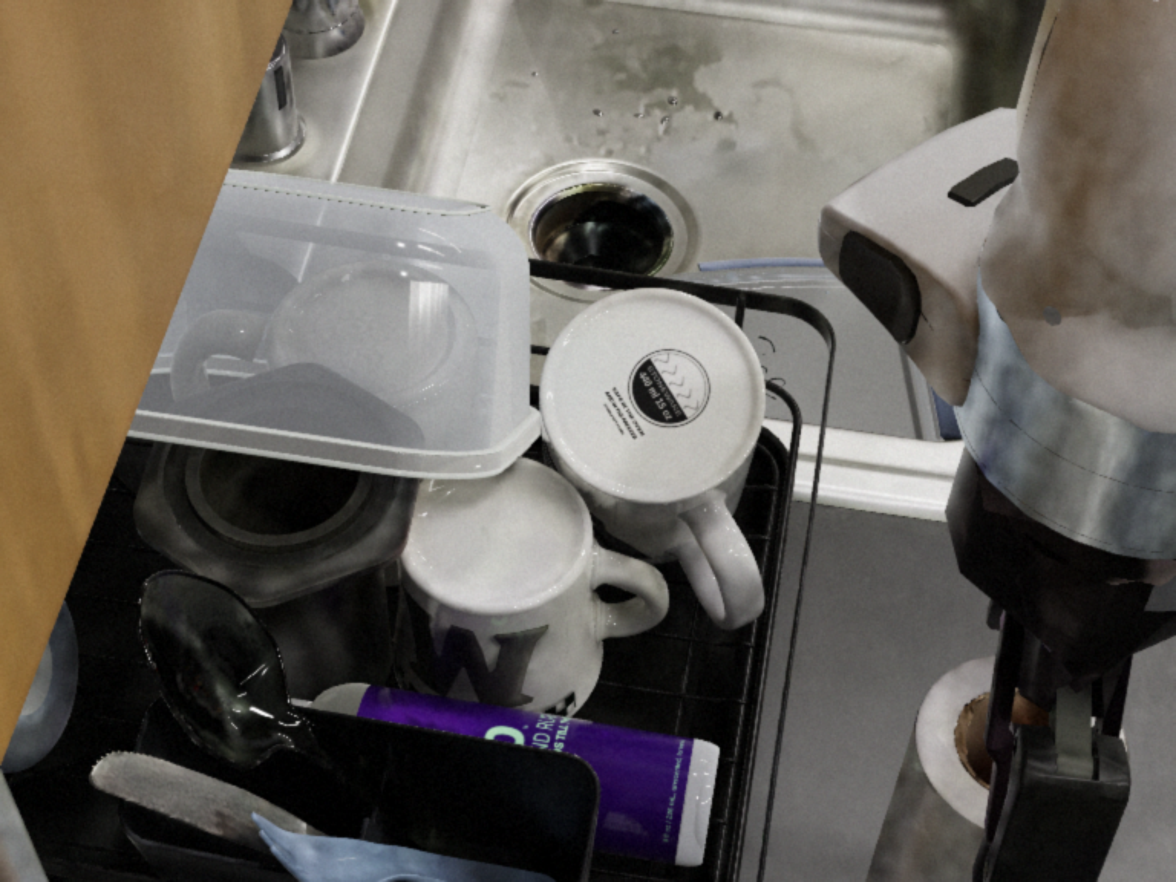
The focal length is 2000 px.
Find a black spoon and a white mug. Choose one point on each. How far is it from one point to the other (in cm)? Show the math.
Black spoon: at (228, 680), depth ≈ 66.0 cm
White mug: at (660, 421), depth ≈ 75.2 cm
Gap across the image ≈ 17.0 cm
Depth gap = 75.2 - 66.0 = 9.2 cm
Distance = sqrt(gap across the image^2 + depth gap^2) = sqrt(17.0^2 + 9.2^2) = 19.3 cm
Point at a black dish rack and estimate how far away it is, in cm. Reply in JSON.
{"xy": [544, 268], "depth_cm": 84.4}
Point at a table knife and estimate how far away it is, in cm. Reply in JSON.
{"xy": [143, 781], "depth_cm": 59.3}
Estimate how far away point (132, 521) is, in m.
0.890
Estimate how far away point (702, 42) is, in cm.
130.6
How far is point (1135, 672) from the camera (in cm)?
87.1
